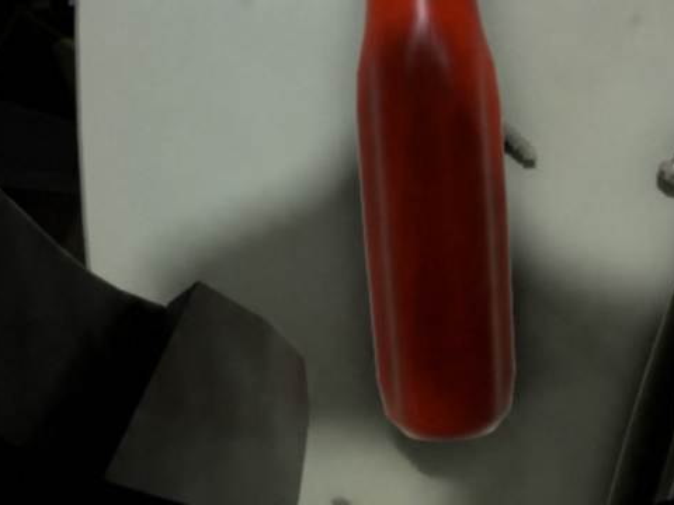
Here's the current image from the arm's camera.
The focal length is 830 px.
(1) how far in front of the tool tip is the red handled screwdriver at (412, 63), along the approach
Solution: 5.6 centimetres in the pointing direction.
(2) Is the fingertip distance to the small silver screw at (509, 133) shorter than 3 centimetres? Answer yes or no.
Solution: No.
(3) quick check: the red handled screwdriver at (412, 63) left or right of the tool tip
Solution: Left, as far as I can tell.
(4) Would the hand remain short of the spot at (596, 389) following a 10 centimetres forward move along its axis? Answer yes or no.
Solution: No.
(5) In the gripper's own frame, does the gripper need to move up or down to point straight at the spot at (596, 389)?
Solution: It's down.
